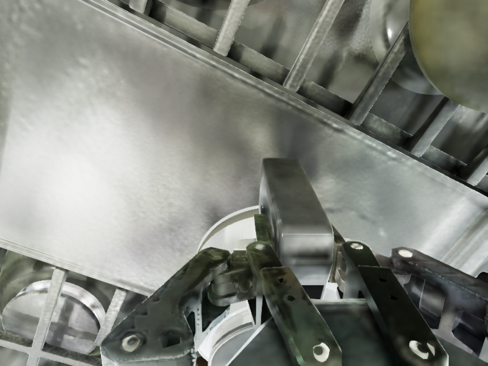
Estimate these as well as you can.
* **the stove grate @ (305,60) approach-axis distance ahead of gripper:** 0.06 m
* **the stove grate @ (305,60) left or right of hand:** right
